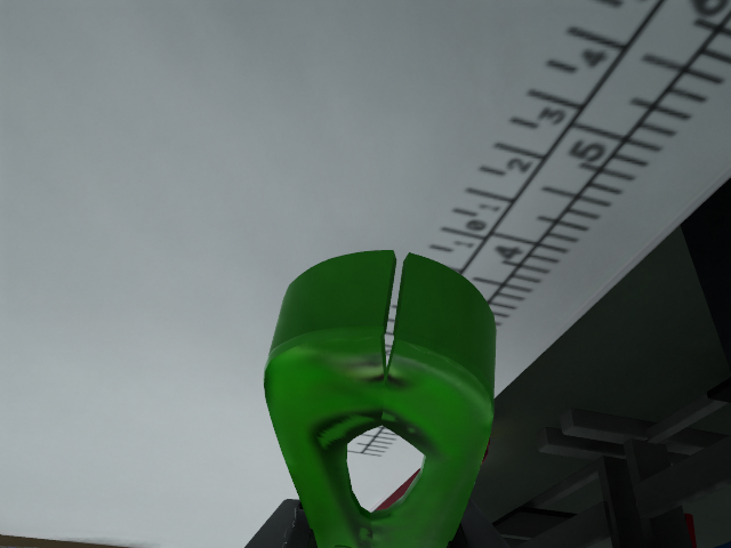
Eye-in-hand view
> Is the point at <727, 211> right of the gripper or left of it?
right
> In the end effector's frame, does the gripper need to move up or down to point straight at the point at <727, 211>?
down
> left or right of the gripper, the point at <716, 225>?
right
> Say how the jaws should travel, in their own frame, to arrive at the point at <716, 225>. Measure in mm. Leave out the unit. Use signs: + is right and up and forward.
[+197, -59, +308]
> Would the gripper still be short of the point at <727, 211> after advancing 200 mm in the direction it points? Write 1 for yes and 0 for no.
1
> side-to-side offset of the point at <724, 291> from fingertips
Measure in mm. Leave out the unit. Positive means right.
+194
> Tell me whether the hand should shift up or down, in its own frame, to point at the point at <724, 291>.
down
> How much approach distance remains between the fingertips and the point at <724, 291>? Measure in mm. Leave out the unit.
277
